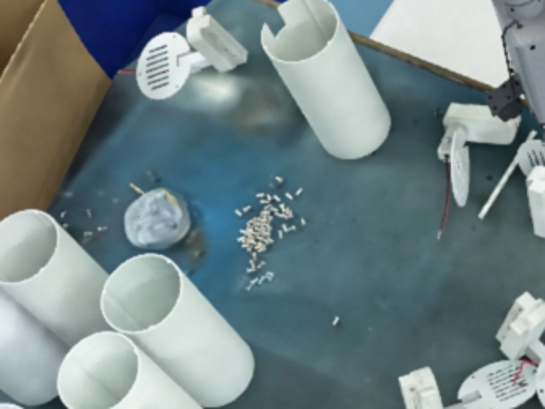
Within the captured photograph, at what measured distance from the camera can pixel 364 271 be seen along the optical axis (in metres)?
1.560

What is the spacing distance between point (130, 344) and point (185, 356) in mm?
61

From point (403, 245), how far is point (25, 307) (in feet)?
1.320

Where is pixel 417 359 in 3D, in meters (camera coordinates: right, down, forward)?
(0.148, 0.159, 1.487)

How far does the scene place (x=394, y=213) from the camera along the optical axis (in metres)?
1.582

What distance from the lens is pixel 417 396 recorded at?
4.577 ft

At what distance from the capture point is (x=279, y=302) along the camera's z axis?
1.578 metres

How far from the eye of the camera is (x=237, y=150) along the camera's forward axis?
1.698 meters

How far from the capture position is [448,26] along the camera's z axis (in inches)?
77.86

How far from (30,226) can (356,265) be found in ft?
1.124

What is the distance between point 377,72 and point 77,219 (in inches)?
15.35

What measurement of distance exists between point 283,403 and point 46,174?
45.9 centimetres

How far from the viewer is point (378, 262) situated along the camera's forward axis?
61.39 inches

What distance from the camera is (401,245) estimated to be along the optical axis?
61.39 inches

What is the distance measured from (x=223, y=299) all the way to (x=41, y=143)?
0.327 m

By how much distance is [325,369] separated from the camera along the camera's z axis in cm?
151.9

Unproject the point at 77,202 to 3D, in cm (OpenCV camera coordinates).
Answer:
(-22.8, -0.3, 174.1)

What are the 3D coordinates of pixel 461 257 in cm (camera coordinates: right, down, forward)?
(19.9, 5.6, 152.7)
